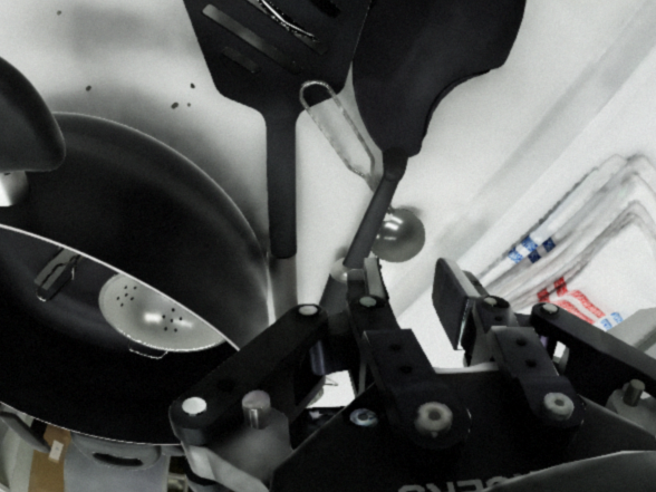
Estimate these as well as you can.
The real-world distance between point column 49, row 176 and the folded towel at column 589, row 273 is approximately 31.4 centimetres.
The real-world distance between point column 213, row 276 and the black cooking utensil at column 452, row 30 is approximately 15.9 centimetres.
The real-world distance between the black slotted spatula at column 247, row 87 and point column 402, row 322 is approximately 21.1 centimetres.
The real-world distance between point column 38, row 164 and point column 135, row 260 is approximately 5.1 centimetres.
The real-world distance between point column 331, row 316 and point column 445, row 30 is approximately 14.4 centimetres.
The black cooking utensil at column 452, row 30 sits 17.4 centimetres from the camera.
